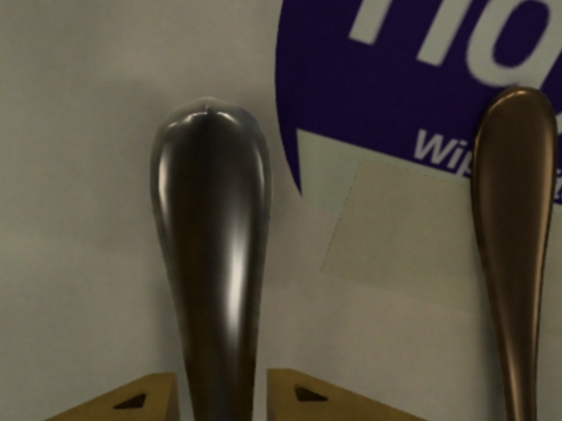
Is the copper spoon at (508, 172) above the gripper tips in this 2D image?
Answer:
Yes
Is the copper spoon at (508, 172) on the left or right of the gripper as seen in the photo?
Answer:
Right
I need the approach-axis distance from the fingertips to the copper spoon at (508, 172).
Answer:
2.4 cm
